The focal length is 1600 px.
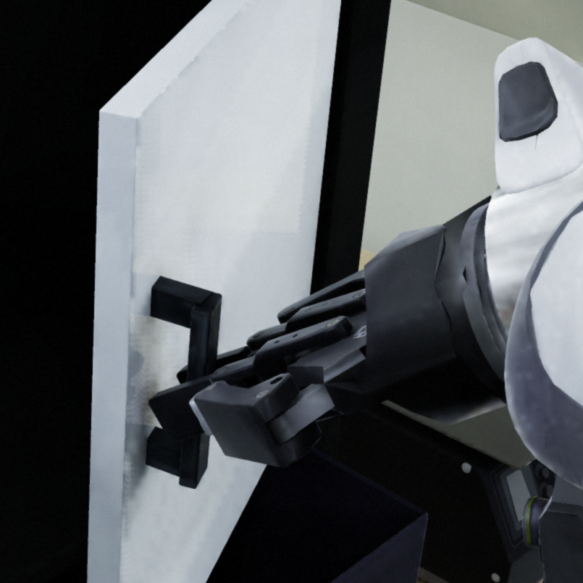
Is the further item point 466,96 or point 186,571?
point 466,96

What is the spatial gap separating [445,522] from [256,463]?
54.2cm

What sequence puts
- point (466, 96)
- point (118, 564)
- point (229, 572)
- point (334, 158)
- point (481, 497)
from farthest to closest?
1. point (466, 96)
2. point (481, 497)
3. point (229, 572)
4. point (334, 158)
5. point (118, 564)

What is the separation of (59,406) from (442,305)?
49.4cm

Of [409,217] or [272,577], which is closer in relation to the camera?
[272,577]

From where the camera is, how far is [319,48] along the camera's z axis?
86.4 centimetres

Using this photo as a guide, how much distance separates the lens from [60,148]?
1.112m

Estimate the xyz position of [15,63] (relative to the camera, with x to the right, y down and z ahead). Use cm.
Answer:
(-19.2, -15.8, 111.2)

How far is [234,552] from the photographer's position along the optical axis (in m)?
1.127

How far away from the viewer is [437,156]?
211.0 cm

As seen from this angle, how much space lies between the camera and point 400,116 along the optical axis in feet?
6.989

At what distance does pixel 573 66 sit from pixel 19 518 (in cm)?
46.3

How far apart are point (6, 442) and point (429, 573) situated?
617 mm

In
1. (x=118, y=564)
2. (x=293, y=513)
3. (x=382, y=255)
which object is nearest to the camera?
(x=382, y=255)

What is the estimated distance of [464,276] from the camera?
0.551m

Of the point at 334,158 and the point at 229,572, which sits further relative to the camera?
the point at 229,572

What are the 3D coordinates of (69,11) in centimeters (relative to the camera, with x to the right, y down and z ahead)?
(-14.7, -18.4, 105.8)

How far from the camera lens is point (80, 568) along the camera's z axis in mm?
1262

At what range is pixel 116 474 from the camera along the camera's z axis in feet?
2.187

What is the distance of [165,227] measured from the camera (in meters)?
0.649

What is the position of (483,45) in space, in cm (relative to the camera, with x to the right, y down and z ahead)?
(24.0, -30.7, 200.3)

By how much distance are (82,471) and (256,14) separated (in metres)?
0.344

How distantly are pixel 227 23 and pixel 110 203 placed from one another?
4.53 inches
